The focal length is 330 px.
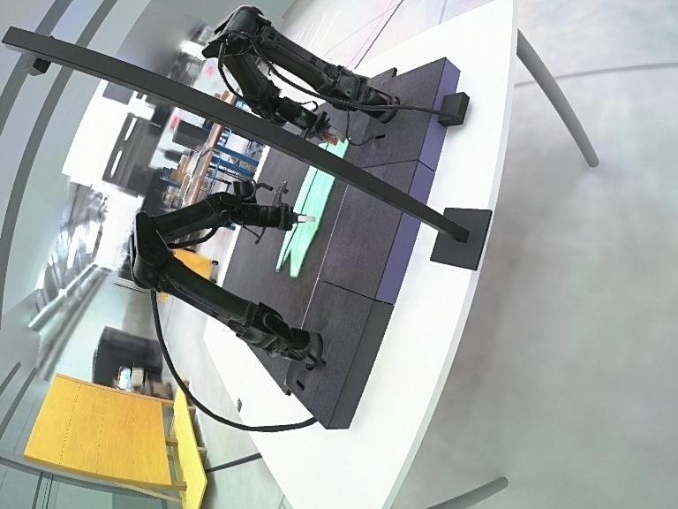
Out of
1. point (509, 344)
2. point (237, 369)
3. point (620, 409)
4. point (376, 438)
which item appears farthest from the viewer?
point (237, 369)

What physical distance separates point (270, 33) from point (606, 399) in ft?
4.30

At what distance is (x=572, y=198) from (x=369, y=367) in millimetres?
996

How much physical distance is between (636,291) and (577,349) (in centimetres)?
27.4

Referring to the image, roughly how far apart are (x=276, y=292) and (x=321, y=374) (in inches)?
17.76

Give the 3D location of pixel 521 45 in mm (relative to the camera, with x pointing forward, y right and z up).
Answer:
(607, 442, 507)

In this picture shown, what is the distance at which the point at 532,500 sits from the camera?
762mm

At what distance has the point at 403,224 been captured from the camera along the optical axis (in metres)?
0.59

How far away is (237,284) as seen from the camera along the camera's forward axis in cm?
143.1

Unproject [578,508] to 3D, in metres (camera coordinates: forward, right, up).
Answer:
(0.624, 0.753, -0.798)

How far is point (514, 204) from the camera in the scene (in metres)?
1.23

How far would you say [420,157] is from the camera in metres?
0.60

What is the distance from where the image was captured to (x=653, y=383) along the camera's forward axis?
60.1cm

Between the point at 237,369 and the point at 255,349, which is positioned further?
the point at 237,369

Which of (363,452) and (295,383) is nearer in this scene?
(363,452)

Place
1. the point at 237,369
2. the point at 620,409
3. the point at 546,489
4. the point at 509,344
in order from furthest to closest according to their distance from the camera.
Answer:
the point at 237,369 → the point at 509,344 → the point at 546,489 → the point at 620,409

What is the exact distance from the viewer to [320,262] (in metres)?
0.87

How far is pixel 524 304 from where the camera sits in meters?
1.07

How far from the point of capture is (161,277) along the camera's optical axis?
54.3 cm

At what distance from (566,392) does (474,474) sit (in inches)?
18.30

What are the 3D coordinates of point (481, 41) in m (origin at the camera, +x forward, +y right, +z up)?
(0.594, 0.323, 0.483)

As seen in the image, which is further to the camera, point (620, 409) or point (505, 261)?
point (505, 261)

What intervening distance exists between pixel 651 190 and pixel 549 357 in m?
0.68
